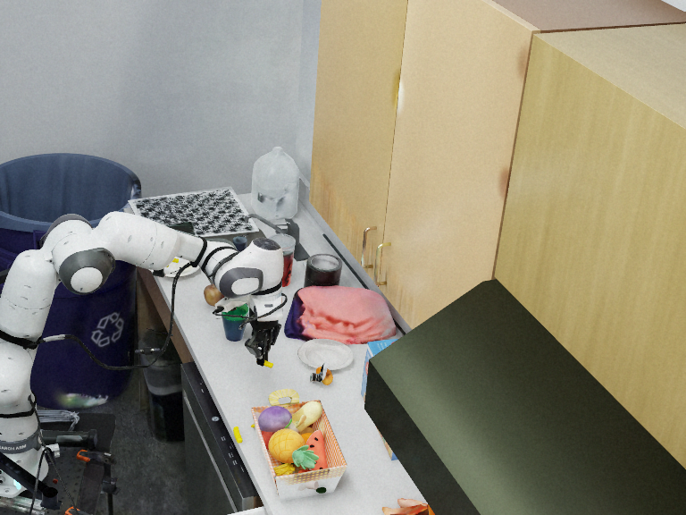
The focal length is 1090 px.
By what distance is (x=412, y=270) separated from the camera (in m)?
2.326

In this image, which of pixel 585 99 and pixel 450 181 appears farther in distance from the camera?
pixel 450 181

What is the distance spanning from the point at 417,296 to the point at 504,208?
1.432ft

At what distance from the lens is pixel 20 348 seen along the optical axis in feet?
8.200

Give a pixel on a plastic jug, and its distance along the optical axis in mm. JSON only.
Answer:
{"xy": [283, 183], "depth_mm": 3734}

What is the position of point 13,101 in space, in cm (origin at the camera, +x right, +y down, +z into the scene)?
(-127.2, -60.2, 419.4)

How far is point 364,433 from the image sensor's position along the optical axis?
283.2 centimetres

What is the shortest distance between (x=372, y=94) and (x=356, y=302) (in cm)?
99.6

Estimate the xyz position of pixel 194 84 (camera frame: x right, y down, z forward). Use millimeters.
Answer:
(-610, -709, 4452)

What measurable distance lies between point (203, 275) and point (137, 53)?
49.56 inches

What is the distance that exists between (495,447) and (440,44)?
0.795 meters

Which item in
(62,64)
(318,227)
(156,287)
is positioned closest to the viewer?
(156,287)

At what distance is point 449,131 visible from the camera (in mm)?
2082

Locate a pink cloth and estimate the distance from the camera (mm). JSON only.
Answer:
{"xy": [361, 313], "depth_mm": 3237}

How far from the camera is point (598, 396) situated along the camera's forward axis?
1.688 metres

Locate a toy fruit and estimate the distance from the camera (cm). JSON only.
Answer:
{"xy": [294, 443], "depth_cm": 263.6}

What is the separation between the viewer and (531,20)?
5.981 feet

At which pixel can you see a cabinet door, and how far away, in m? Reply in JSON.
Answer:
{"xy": [361, 35], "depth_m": 2.406}

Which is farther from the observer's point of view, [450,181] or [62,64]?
[62,64]

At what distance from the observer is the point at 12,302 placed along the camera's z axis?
2393 millimetres

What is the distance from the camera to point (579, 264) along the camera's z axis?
1.729 metres

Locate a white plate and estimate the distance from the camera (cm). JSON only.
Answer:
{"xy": [317, 353], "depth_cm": 312.4}
